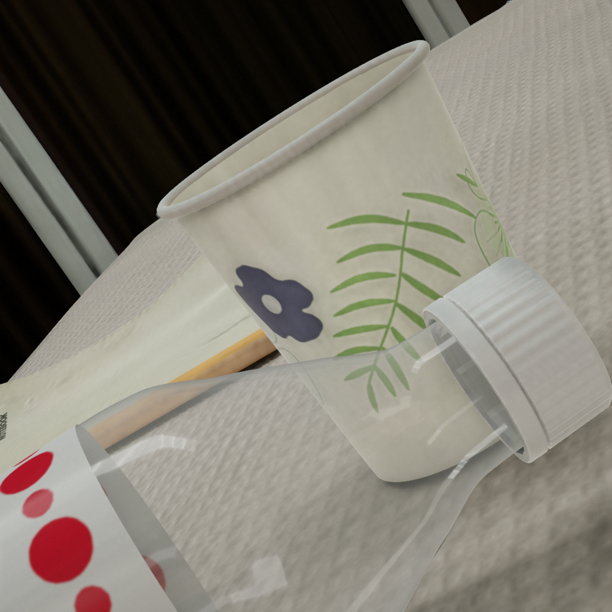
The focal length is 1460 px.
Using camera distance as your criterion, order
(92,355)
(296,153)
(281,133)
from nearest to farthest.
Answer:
(296,153), (281,133), (92,355)

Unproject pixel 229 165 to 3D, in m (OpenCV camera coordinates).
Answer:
(-0.018, -0.034, 0.353)

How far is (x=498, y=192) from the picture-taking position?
0.533 meters

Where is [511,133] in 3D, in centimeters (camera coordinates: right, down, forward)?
(8.8, -7.4, 62.3)

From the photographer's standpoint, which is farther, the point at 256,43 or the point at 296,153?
the point at 256,43

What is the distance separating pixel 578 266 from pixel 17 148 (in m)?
0.780

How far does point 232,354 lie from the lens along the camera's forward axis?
0.506m

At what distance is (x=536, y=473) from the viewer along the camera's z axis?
0.292m

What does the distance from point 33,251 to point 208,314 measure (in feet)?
1.751

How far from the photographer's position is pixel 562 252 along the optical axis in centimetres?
41.9

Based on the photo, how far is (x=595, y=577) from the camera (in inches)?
9.48

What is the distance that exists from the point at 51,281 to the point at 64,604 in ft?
2.943

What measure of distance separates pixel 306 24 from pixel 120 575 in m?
1.277

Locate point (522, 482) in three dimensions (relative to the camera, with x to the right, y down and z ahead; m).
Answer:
(0.043, 0.035, 0.292)

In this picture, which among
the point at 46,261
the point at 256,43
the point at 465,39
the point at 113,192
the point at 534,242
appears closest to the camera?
the point at 534,242

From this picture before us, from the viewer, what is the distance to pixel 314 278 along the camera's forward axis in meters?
0.301

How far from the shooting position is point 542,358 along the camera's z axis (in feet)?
0.774

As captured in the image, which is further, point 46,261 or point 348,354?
point 46,261

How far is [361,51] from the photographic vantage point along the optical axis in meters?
1.508

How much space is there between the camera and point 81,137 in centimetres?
116.9

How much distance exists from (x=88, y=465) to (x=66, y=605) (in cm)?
2.3

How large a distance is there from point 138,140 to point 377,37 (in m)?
0.413

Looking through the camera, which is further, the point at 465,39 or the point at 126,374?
the point at 465,39
